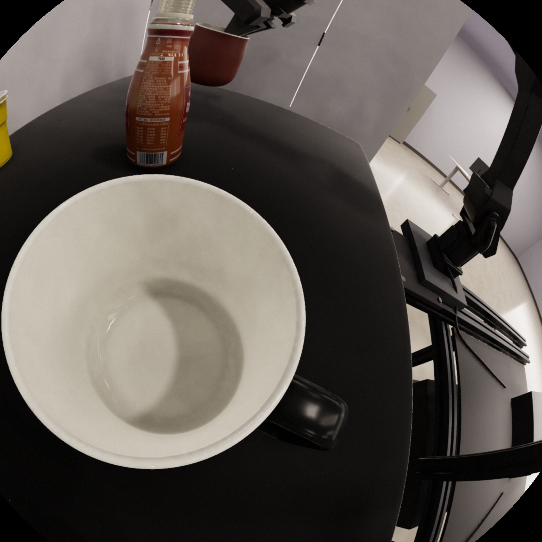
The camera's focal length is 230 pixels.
- How far from the camera would you say the black mug at (126, 323) is? Give it in cm. Number only.
= 11.4
- How far from the camera would you say the brown coffee bottle at (157, 148) is? Give it in cm. Number only.
= 17.0
- How far from the camera would you say the spot at pixel (122, 237) is? Give it in cm. Number only.
= 8.5
- How far from the camera would you say the spot at pixel (263, 256) is? Give it in cm. Number only.
= 7.9
- How far from the camera would you say the spot at pixel (383, 425) is? Give it in cm. Number only.
= 13.7
